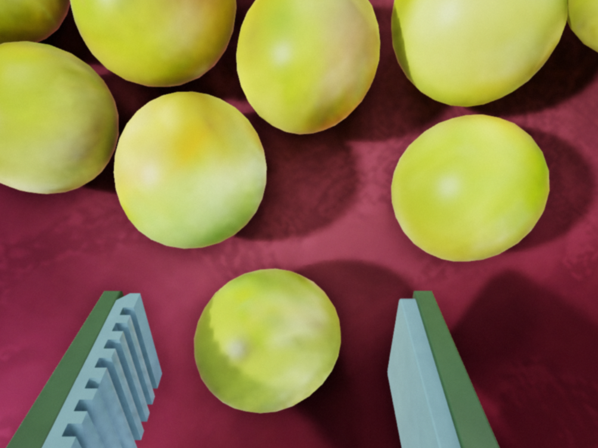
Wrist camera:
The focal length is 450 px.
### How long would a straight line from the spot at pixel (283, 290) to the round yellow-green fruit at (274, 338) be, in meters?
~0.010 metres

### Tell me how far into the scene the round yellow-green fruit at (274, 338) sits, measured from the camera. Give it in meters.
~0.085 metres

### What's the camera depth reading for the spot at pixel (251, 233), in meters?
~0.118 metres

